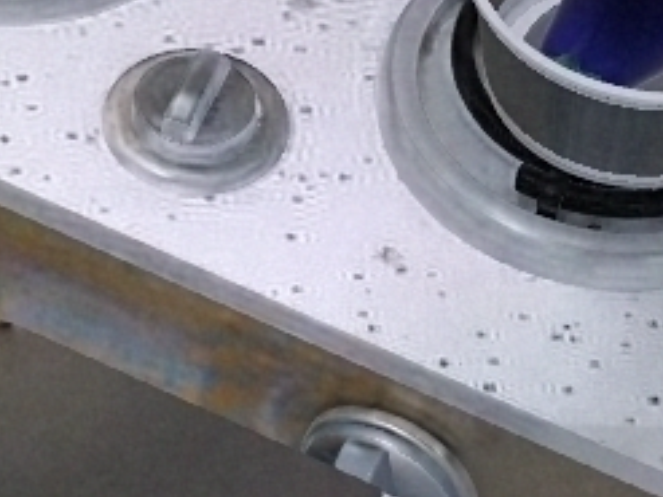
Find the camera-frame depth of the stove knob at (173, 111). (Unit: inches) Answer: 45.8
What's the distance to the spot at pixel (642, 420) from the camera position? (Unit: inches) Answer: 44.5
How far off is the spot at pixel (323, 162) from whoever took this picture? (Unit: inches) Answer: 46.5
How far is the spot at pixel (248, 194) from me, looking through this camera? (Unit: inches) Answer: 46.1
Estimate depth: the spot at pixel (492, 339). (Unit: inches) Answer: 45.1
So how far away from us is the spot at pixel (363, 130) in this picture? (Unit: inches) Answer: 46.9
